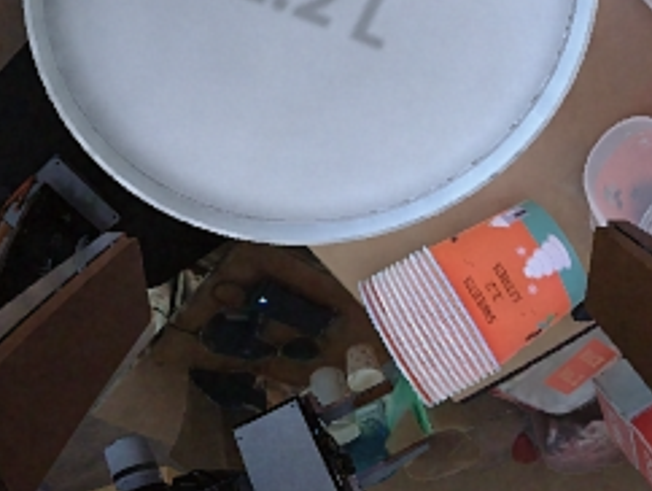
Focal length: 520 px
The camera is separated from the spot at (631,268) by six centimetres.
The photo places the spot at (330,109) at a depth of thirteen centimetres.
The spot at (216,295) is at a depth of eighty-nine centimetres.
